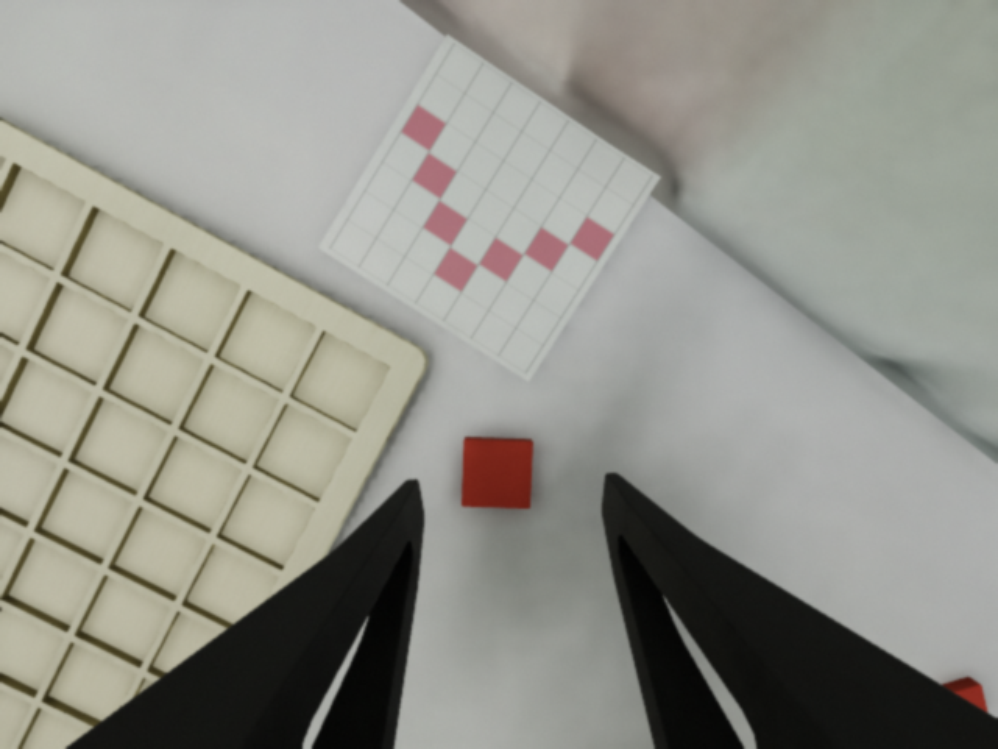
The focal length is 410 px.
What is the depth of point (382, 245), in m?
0.146
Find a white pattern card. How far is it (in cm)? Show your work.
Position in the image: (534, 219)
Edge pixels: (382, 140), (595, 276)
Apparent span = √((595 − 382)² + (276 − 140)²) = 253 px
True span ≈ 9.0 cm
Depth = focal length × true span / apparent span = 410 × 9.0 / 253 = 14.6 cm
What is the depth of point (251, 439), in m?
0.148
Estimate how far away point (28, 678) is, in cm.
15.4
